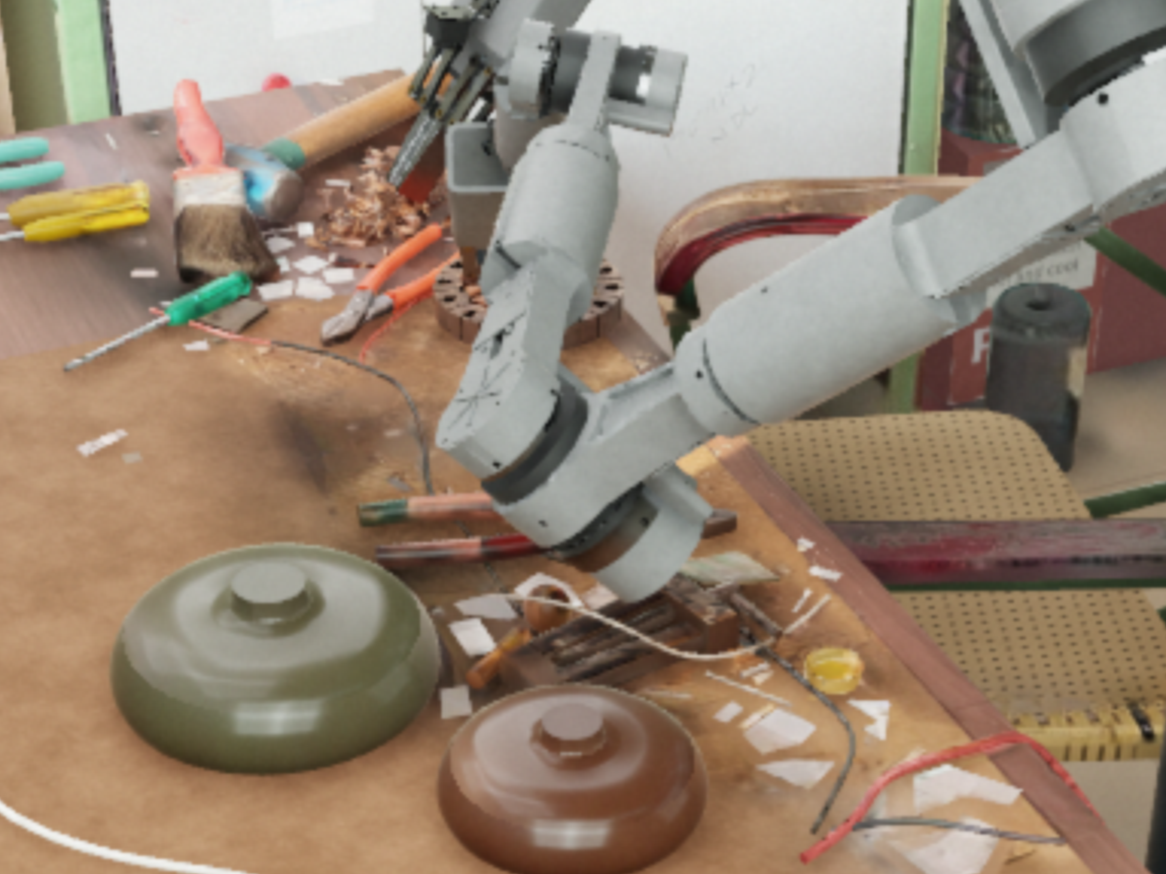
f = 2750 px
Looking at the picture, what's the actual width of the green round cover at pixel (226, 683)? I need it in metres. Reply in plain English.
0.18 m, roughly.
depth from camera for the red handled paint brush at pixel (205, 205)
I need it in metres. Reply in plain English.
Maybe 1.91 m.
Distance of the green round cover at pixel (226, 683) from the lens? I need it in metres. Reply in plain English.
That's 1.43 m.
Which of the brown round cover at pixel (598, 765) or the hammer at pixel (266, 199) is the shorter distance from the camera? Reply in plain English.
The nearer one is the brown round cover.
